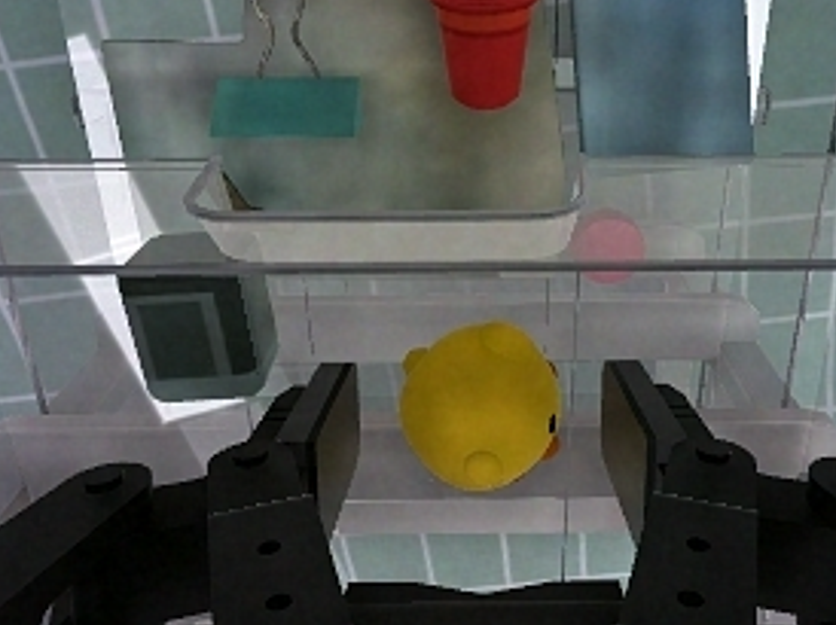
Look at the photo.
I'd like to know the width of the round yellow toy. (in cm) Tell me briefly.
Around 3.4 cm, I'd say.
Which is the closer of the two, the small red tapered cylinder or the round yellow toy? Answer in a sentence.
The round yellow toy is closest.
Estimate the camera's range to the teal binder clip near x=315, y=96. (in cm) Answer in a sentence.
That's 19.5 cm.
